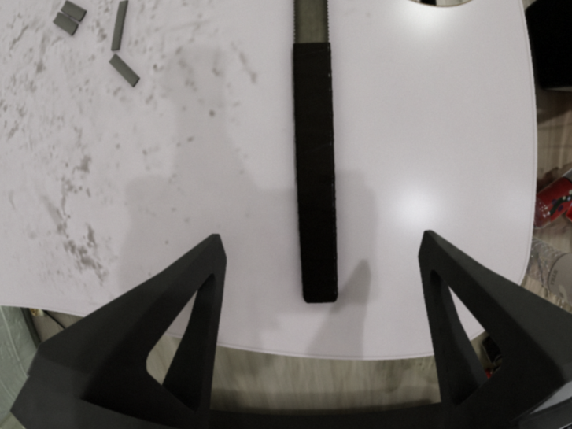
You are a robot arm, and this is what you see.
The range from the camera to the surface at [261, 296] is sixteen centimetres.
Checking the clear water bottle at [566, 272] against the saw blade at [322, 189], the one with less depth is the saw blade.
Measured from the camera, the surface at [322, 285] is fifteen centimetres away.
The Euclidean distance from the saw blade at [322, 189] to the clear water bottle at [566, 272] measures thirty-five centimetres.
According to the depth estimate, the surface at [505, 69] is twelve centimetres from the camera.
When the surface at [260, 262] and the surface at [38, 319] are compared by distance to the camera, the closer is the surface at [260, 262].
